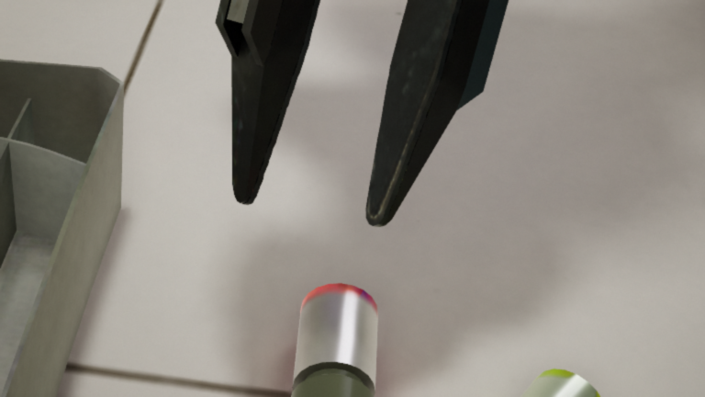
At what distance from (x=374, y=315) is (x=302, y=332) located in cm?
1.9

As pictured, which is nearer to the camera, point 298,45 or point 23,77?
point 298,45

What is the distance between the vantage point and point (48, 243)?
0.31 meters

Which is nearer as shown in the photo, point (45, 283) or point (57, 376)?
point (45, 283)

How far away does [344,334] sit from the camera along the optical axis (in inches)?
10.90

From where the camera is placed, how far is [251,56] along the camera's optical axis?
0.765 feet

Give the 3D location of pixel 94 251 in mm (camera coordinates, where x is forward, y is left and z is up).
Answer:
(299, 66, -13)

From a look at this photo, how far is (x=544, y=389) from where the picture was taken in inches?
10.73

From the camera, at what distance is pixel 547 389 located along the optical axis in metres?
0.27

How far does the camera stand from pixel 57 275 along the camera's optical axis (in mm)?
256

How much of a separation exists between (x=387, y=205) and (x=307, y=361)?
4.6 cm

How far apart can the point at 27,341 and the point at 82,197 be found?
0.05 meters

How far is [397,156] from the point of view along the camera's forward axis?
0.25m

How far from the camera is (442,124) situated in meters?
0.25

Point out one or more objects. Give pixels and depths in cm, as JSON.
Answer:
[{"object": "vial", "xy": [350, 357], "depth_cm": 27.2}]

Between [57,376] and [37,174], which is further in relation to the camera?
[37,174]

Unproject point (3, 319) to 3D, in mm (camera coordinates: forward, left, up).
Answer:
(291, 87, -30)

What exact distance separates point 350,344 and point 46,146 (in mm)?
108
